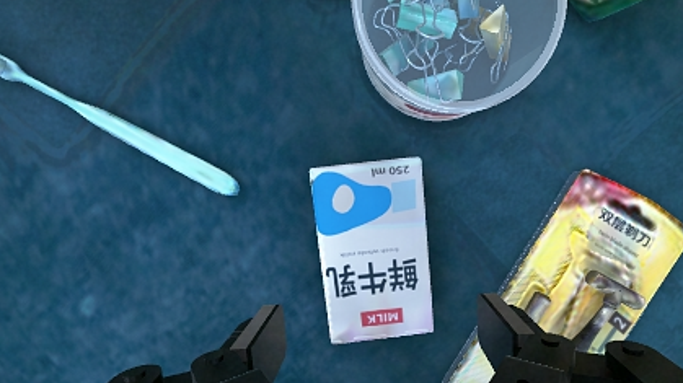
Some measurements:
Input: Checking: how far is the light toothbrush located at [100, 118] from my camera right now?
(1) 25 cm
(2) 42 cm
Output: (1) 25 cm
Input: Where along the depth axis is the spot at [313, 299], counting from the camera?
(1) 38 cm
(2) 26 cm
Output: (2) 26 cm
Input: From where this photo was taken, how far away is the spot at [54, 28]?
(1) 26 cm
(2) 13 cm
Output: (1) 26 cm
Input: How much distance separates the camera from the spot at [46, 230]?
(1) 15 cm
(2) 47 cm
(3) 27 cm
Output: (3) 27 cm
